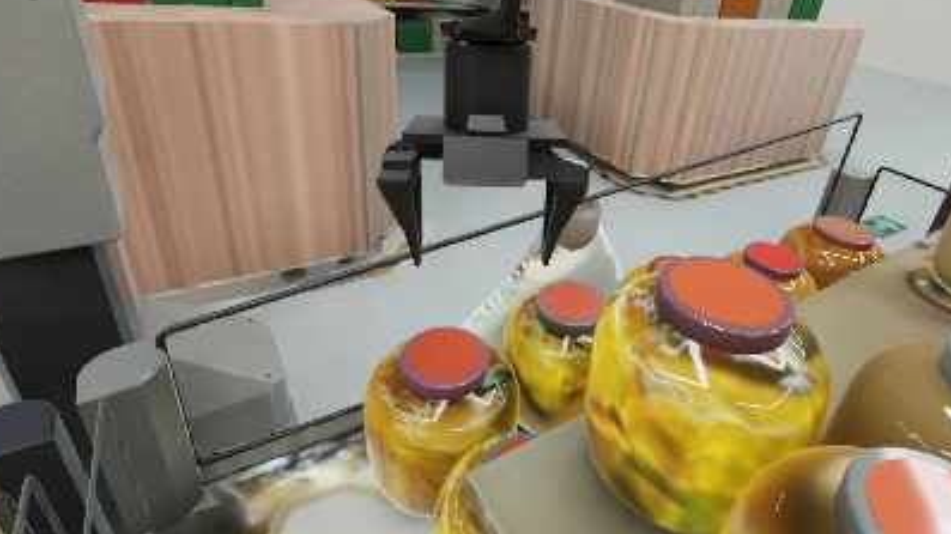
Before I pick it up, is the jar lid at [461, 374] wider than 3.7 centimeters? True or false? True.
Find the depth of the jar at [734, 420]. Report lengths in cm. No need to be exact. 25
